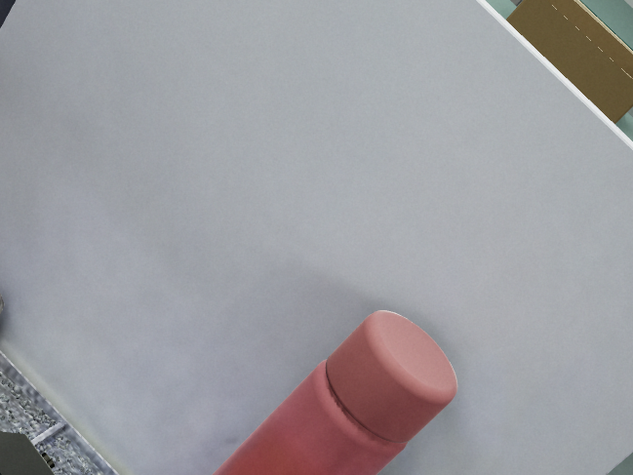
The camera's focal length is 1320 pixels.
Operator: I want to know how far the spot at (215,61) is from the spot at (347,57). (Unit: millimetres)
Robot: 84
Operator: How far is the spot at (588,437) from me, looking through this camera in millimetres?
Robot: 755
Operator: For the spot at (1,265) and the spot at (347,57), whose distance to the camera is larger?
Robot: spot at (1,265)
Operator: The spot at (518,193) and the spot at (137,412): distance in millimetres?
Robot: 297
Operator: the depth at the spot at (137,412) in millimetres?
Robot: 862
